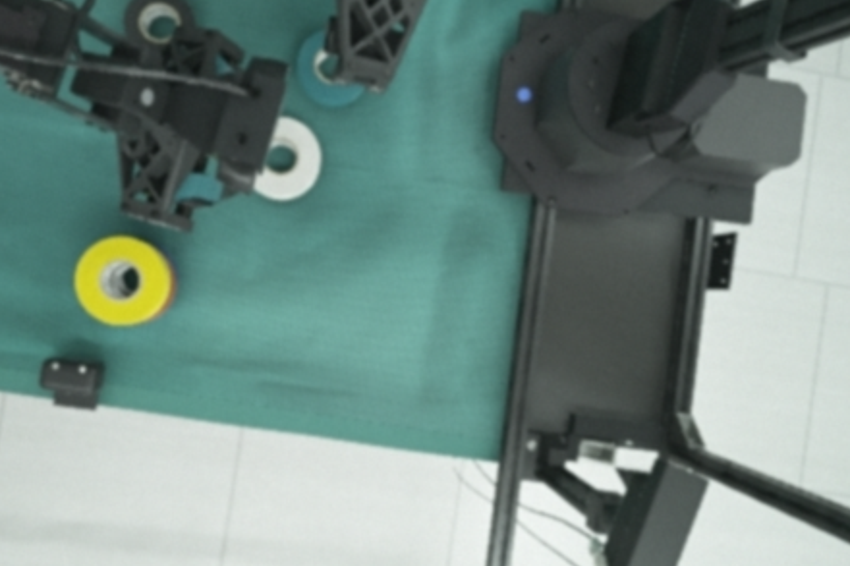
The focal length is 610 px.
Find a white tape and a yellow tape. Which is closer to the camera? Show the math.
White tape: at (302, 178), depth ~ 58.6 cm
Yellow tape: at (159, 281), depth ~ 53.1 cm
Comparison: 53.1 < 58.6
Closer: yellow tape
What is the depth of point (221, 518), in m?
1.317
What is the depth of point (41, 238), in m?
0.581
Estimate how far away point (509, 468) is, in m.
0.606
